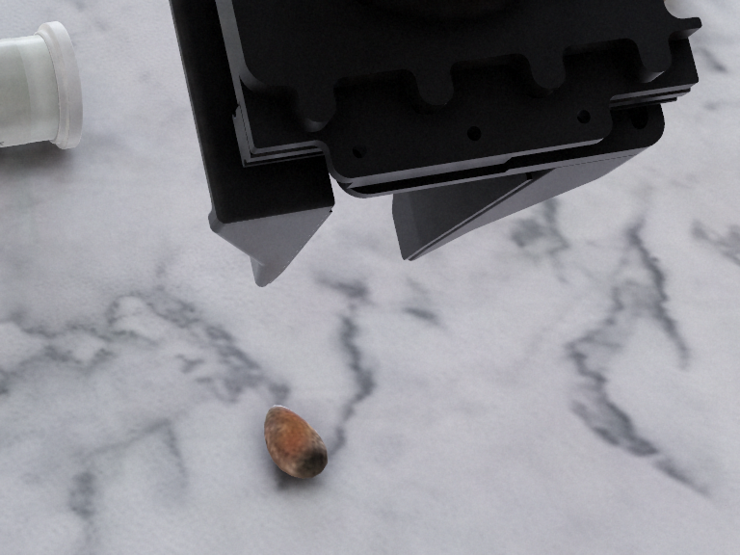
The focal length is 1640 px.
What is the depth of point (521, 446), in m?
0.400
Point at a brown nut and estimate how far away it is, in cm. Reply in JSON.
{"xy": [306, 455], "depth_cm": 37.6}
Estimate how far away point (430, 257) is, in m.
0.449
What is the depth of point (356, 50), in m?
0.262
